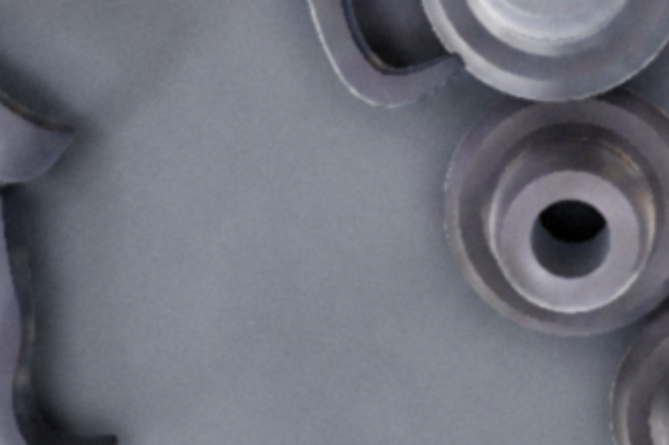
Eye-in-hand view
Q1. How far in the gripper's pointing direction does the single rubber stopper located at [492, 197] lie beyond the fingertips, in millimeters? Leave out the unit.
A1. 110

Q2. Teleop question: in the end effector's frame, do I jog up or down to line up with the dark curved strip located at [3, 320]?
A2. down

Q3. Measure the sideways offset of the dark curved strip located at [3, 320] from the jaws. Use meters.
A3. left 0.060

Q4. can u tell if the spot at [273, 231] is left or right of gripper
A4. left

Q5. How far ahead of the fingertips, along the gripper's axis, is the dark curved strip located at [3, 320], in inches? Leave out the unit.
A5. 4.4

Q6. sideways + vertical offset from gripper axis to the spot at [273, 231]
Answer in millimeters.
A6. left 25, down 30

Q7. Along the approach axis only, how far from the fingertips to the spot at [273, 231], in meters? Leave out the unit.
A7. 0.117

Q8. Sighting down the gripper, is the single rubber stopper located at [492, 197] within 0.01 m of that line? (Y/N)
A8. N.

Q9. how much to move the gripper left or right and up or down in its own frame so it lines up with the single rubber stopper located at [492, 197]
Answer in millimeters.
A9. right 3, down 24

